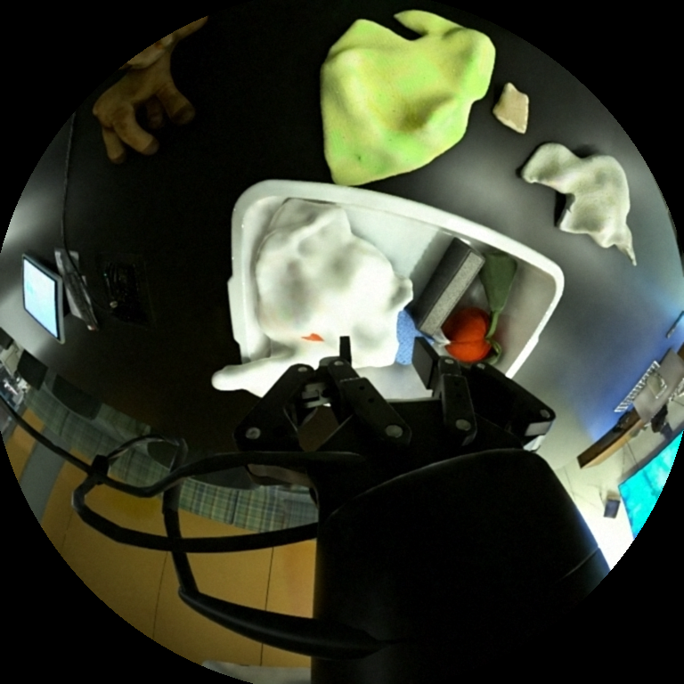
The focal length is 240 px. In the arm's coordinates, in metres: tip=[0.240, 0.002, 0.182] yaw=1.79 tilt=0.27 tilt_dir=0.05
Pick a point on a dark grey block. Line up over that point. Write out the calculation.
Dark grey block: at (444, 277)
Spot straight below the gripper: (372, 286)
Error right in the picture ~ 0.089 m
Error up in the picture ~ 0.006 m
Picture right, in the arm's axes = (cos(yaw), sin(yaw)) = (cos(1.79), sin(1.79)) = (-0.217, 0.976)
Picture up, in the arm's axes = (-sin(yaw), cos(yaw)) = (-0.976, -0.217)
Move = error right * picture right + error up * picture up = 0.089 * (-0.217, 0.976) + 0.006 * (-0.976, -0.217) = (-0.025, 0.086) m
Goal = tip + move = (0.240, 0.002) + (-0.025, 0.086) = (0.215, 0.088) m
Length of the move = sqrt((-0.025)**2 + 0.086**2) = 0.090 m
Lined up already (within 0.02 m)? 0.090 >= 0.02, so no
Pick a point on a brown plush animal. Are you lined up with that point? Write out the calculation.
Brown plush animal: at (150, 147)
Spot straight below the gripper: (372, 286)
Error right in the picture ~ -0.281 m
Error up in the picture ~ 0.197 m
Picture right, in the arm's axes = (cos(yaw), sin(yaw)) = (cos(1.79), sin(1.79)) = (-0.217, 0.976)
Picture up, in the arm's axes = (-sin(yaw), cos(yaw)) = (-0.976, -0.217)
Move = error right * picture right + error up * picture up = -0.281 * (-0.217, 0.976) + 0.197 * (-0.976, -0.217) = (-0.131, -0.317) m
Goal = tip + move = (0.240, 0.002) + (-0.131, -0.317) = (0.109, -0.315) m
Length of the move = sqrt((-0.131)**2 + (-0.317)**2) = 0.343 m
Lined up (within 0.02 m)? 0.343 >= 0.02, so no
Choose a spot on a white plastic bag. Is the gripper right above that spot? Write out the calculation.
White plastic bag: at (336, 294)
Spot straight below the gripper: (372, 286)
Error right in the picture ~ -0.037 m
Error up in the picture ~ 0.002 m
Picture right, in the arm's axes = (cos(yaw), sin(yaw)) = (cos(1.79), sin(1.79)) = (-0.217, 0.976)
Picture up, in the arm's axes = (-sin(yaw), cos(yaw)) = (-0.976, -0.217)
Move = error right * picture right + error up * picture up = -0.037 * (-0.217, 0.976) + 0.002 * (-0.976, -0.217) = (0.006, -0.037) m
Goal = tip + move = (0.240, 0.002) + (0.006, -0.037) = (0.246, -0.035) m
Length of the move = sqrt(0.006**2 + (-0.037)**2) = 0.037 m
Lined up (within 0.02 m)? 0.037 >= 0.02, so no
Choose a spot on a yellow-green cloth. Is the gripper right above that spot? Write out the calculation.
Yellow-green cloth: at (374, 104)
Spot straight below the gripper: (372, 286)
Error right in the picture ~ -0.003 m
Error up in the picture ~ 0.199 m
Picture right, in the arm's axes = (cos(yaw), sin(yaw)) = (cos(1.79), sin(1.79)) = (-0.217, 0.976)
Picture up, in the arm's axes = (-sin(yaw), cos(yaw)) = (-0.976, -0.217)
Move = error right * picture right + error up * picture up = -0.003 * (-0.217, 0.976) + 0.199 * (-0.976, -0.217) = (-0.194, -0.046) m
Goal = tip + move = (0.240, 0.002) + (-0.194, -0.046) = (0.046, -0.044) m
Length of the move = sqrt((-0.194)**2 + (-0.046)**2) = 0.199 m
Lined up (within 0.02 m)? 0.199 >= 0.02, so no
